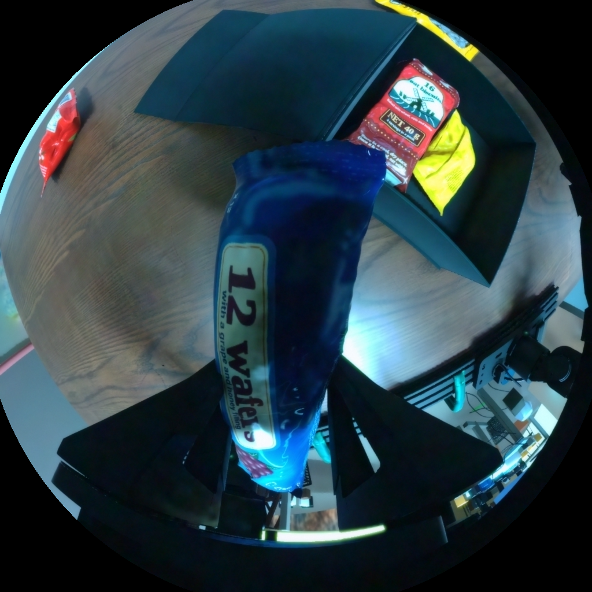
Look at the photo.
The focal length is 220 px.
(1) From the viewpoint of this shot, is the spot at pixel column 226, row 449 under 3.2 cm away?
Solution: Nope
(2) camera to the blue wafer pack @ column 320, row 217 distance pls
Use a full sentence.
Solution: The blue wafer pack @ column 320, row 217 appears at a camera distance of 5 cm.
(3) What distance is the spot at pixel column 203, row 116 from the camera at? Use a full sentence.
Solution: From where the picture was taken, the spot at pixel column 203, row 116 is about 13 cm away.
